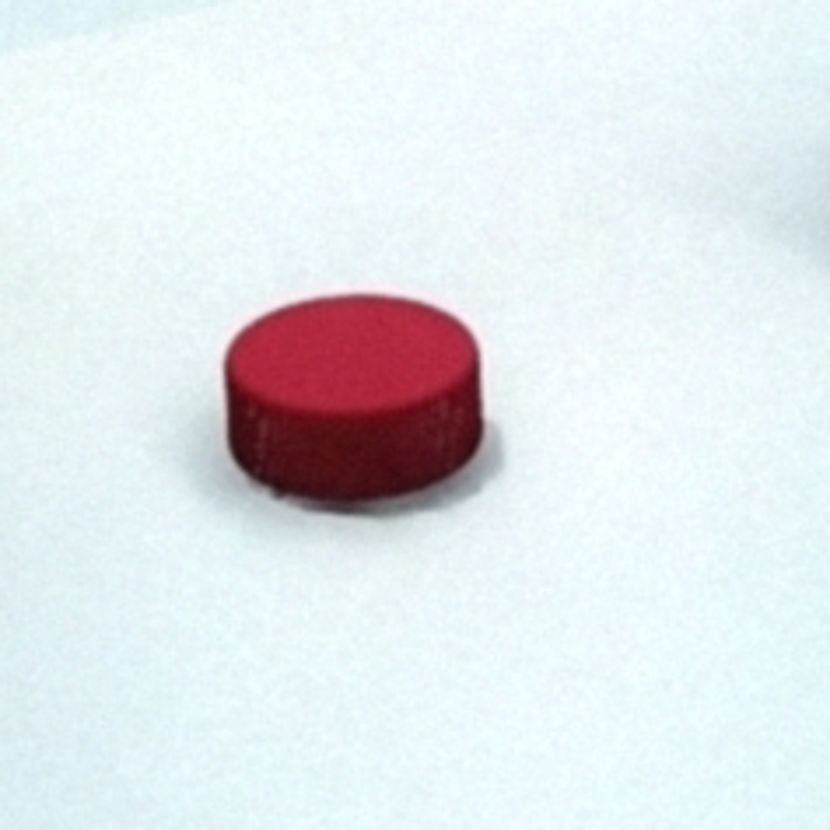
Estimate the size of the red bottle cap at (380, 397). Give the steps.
True span ≈ 3.1 cm
Opposite edges: (224, 397), (482, 397)
Span in the image = 482 − 224 = 258 px
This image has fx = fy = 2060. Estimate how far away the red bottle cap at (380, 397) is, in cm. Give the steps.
Depth = focal length × true span ÷ span in the image = 2060 × 3.1 ÷ 258 = 24.8 cm
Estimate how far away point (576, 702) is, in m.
0.208
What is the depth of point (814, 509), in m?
0.240
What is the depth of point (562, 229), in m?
0.309
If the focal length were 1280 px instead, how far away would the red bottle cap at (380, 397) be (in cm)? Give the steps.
Depth = focal length × true span ÷ span in the image = 1280 × 3.1 ÷ 258 = 15.4 cm
